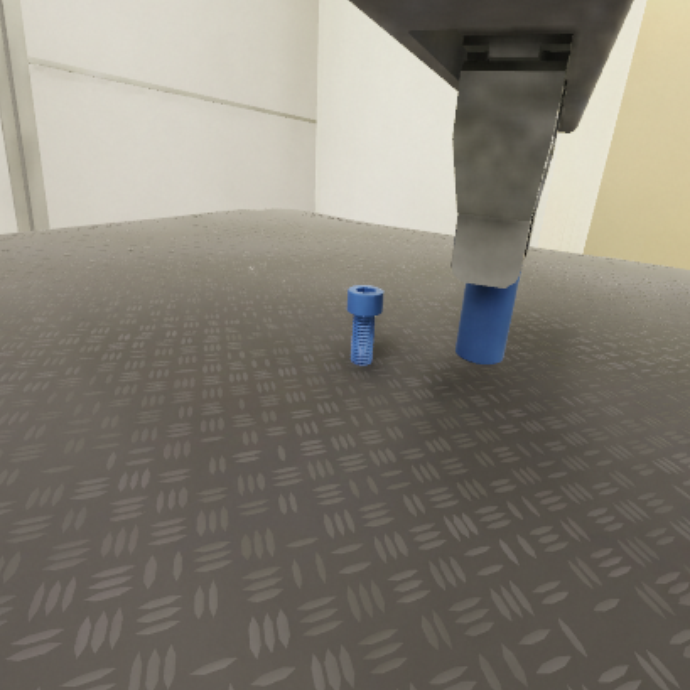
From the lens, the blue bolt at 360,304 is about 5.7 inches away.
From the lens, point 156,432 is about 4.7 inches away.
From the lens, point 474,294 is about 5.0 inches away.
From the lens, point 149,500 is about 3.8 inches away.
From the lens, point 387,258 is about 13.0 inches away.
